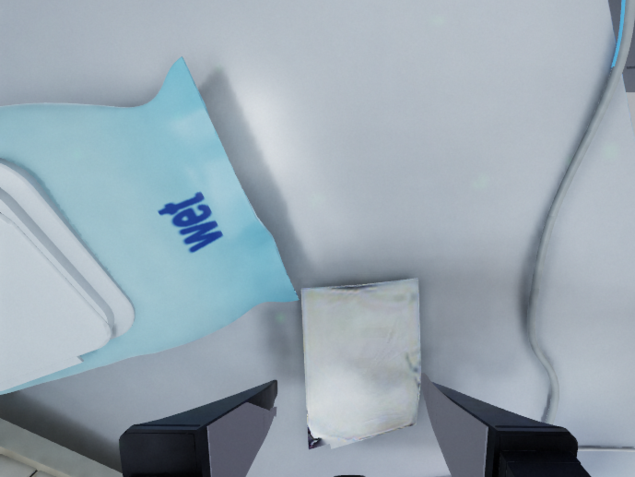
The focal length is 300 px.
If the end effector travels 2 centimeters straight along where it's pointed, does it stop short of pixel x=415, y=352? nope
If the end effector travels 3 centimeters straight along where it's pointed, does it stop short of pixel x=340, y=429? nope
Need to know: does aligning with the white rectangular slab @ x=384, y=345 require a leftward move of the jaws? nope
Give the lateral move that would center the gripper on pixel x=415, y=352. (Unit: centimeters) right 4.0 centimeters
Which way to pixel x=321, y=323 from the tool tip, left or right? left
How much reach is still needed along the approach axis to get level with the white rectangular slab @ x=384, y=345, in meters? 0.007 meters
